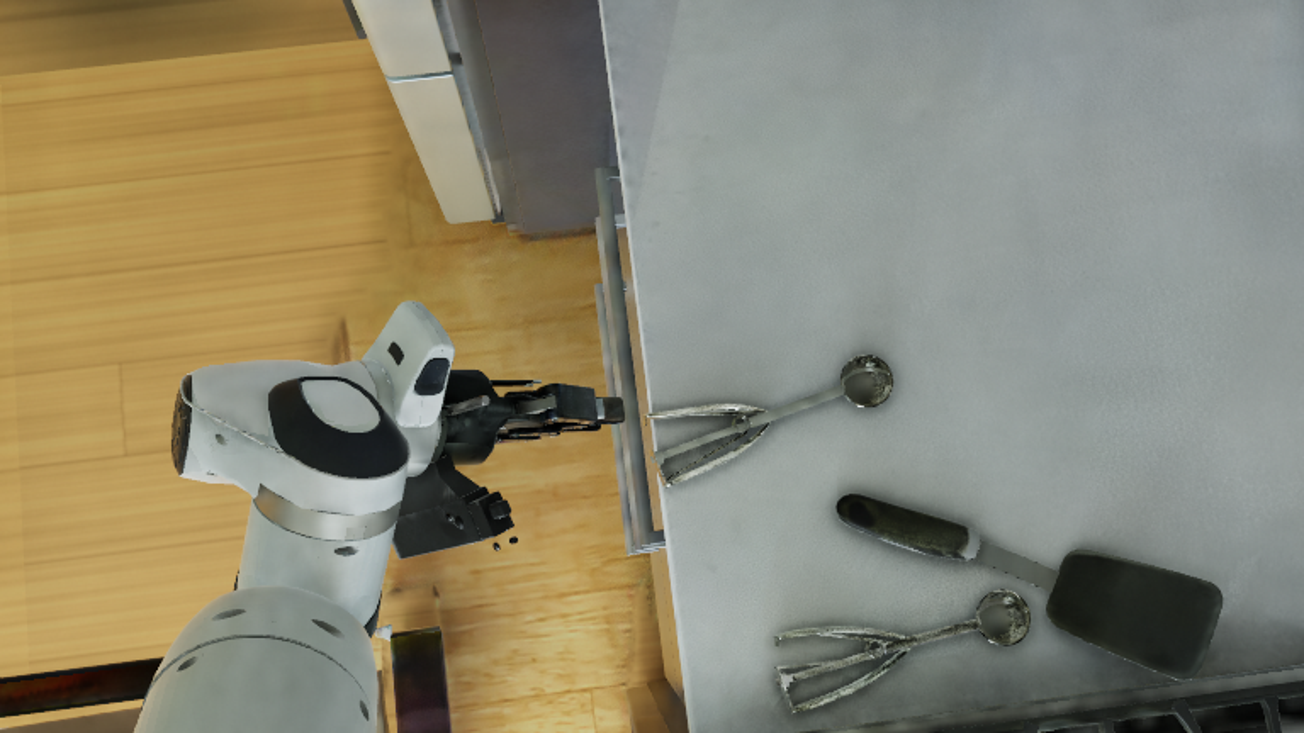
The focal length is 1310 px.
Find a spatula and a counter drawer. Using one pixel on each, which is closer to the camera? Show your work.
Spatula: pixel (1145, 630), depth ≈ 98.8 cm
Counter drawer: pixel (639, 474), depth ≈ 110.6 cm
Comparison: 98.8 < 110.6
Answer: spatula
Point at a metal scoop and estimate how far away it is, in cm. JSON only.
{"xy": [995, 620], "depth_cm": 102.6}
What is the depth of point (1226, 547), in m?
1.044
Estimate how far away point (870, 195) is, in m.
1.080
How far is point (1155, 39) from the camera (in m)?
1.112
